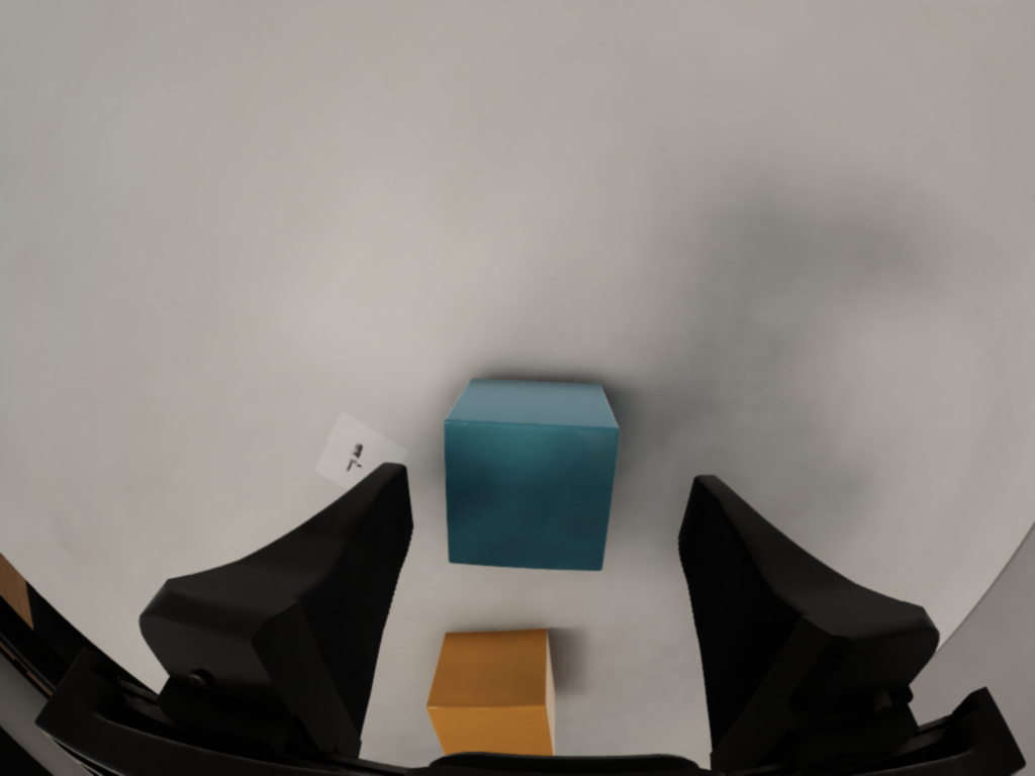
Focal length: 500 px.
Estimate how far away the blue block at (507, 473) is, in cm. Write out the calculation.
Real span ≈ 4.0 cm
Endpoints: (444, 471), (614, 478)
Span in the image = √((614 - 444)² + (478 - 471)²) = 170 px
Depth = focal length × real span / span in the image = 500 × 4.0 / 170 = 11.8 cm
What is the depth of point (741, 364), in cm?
14.7
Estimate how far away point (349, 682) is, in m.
0.079
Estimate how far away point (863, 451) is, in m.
0.152
